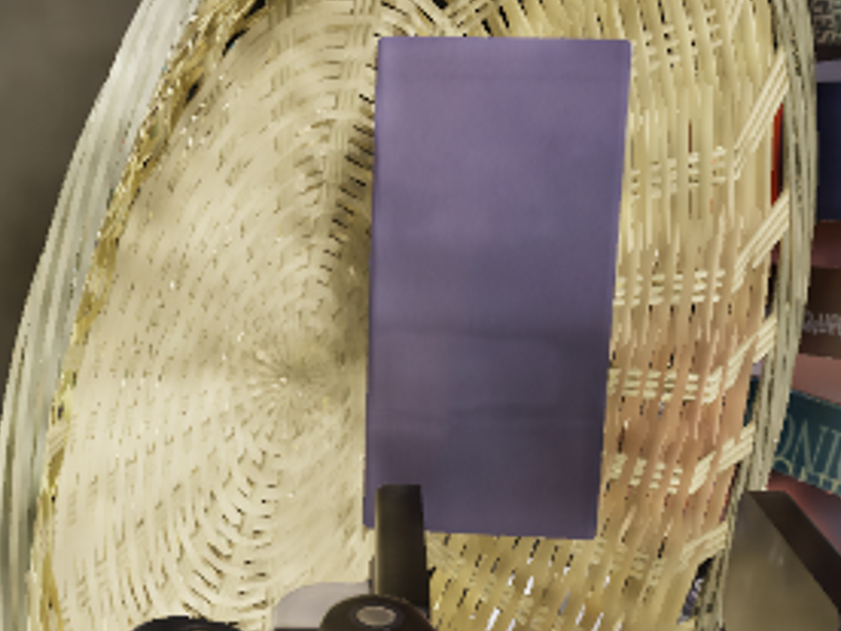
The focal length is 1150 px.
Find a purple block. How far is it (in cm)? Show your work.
Position in the image: (537, 242)
Endpoints: (481, 532), (504, 37)
Size in pixels = √((504 - 481)² + (532 - 37)²) = 496 px
Physical size ≈ 7.4 cm
Depth = focal length · physical size / size in pixels = 1150 · 7.4 / 496 = 17.2 cm
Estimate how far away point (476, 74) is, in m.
0.167
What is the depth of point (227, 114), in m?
0.215
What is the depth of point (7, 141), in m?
0.194
